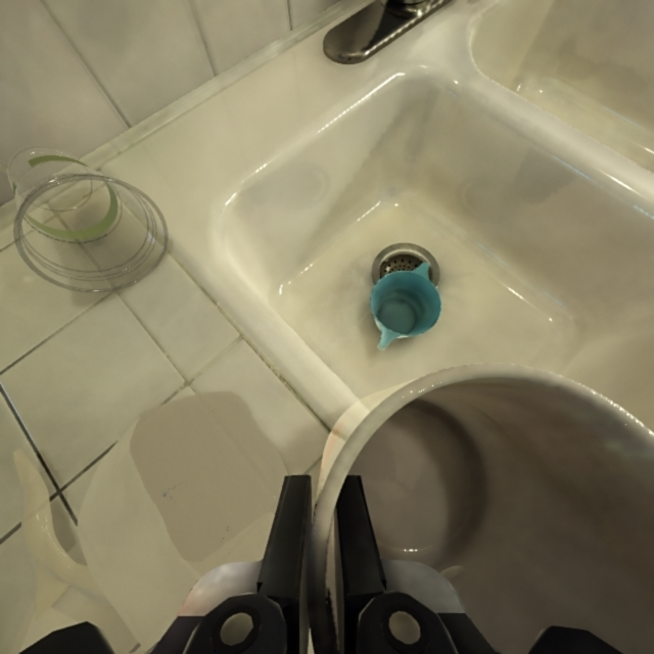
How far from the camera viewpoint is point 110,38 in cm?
24.4

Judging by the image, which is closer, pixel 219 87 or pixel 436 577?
pixel 436 577

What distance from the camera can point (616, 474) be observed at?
0.235 ft

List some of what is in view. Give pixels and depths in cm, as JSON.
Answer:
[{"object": "blue cup", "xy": [393, 307], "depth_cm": 45.9}, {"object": "clear cup", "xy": [74, 202], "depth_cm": 27.2}, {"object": "plastic bag", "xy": [220, 468], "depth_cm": 20.4}]

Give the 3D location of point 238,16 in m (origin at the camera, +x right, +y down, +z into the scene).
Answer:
(-0.091, -0.320, 0.296)

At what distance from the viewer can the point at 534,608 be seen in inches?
3.47

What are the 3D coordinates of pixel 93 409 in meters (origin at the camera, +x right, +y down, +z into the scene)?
(-0.180, 0.063, 0.221)

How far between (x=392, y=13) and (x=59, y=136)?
0.392m

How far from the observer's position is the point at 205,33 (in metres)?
0.286

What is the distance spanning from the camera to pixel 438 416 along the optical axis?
0.150m

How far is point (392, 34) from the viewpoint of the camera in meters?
0.341

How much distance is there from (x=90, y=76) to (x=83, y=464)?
32.4cm

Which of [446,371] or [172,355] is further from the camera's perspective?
[172,355]

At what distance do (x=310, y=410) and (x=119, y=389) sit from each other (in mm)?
151

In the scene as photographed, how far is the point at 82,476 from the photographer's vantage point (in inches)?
8.11

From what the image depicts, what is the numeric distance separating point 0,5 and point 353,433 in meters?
0.361

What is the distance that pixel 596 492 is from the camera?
7.9 cm

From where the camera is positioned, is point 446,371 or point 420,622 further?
point 446,371
